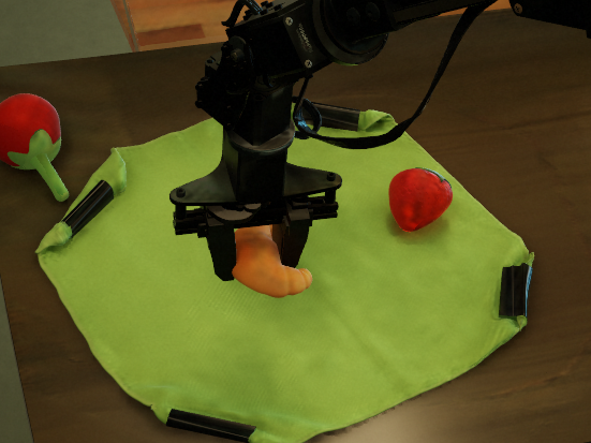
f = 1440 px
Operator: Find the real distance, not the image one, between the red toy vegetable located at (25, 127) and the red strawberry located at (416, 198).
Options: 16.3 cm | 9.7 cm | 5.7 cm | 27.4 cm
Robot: 27.4 cm
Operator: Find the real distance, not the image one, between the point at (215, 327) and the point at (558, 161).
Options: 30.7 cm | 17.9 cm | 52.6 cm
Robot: 30.7 cm
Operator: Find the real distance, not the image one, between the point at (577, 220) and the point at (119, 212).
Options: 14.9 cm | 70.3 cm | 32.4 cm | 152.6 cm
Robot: 32.4 cm
